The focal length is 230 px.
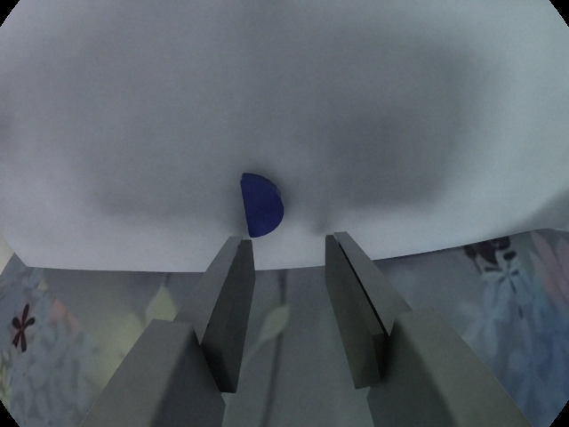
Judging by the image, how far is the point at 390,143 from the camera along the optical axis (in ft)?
0.223

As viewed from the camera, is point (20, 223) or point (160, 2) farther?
point (20, 223)

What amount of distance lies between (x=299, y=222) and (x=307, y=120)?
0.039 metres

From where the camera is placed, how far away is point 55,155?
62 millimetres

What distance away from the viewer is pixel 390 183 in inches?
3.07

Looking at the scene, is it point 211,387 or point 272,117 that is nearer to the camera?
point 211,387

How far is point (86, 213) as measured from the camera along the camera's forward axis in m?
0.082

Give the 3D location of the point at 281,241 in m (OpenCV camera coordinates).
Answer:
(-0.001, 0.011, 0.095)

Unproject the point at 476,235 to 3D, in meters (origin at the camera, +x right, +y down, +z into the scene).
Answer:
(0.107, 0.012, 0.100)

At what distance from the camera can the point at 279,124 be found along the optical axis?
0.064m

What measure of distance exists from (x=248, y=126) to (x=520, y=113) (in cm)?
11.0

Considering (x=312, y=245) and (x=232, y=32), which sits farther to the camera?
(x=312, y=245)

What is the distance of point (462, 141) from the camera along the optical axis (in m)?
0.066

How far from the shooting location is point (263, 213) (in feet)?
0.259

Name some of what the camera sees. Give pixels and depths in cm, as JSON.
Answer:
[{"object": "blue curved tile", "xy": [262, 219], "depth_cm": 8.1}]

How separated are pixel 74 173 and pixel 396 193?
13.0cm

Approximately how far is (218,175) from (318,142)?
34 mm

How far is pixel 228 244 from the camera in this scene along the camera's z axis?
65 millimetres
